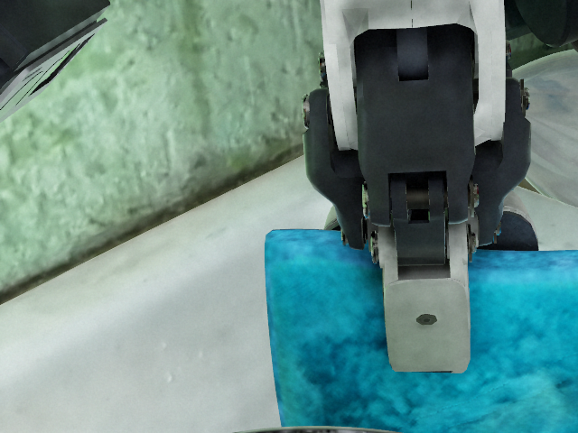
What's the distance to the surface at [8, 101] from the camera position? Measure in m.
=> 0.22 meters
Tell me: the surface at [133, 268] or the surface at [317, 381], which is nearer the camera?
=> the surface at [317, 381]
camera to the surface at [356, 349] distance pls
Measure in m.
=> 0.26 meters
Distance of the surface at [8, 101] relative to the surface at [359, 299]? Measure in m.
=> 0.10 meters
